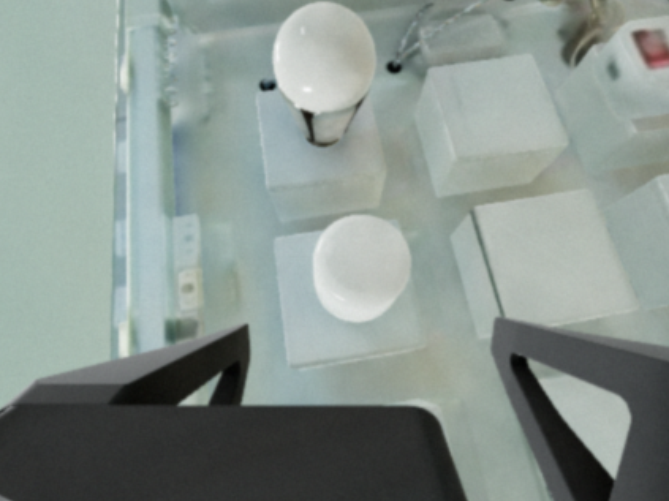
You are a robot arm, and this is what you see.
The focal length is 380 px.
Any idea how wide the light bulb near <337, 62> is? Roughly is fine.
0.06m
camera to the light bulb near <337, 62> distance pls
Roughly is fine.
0.20m
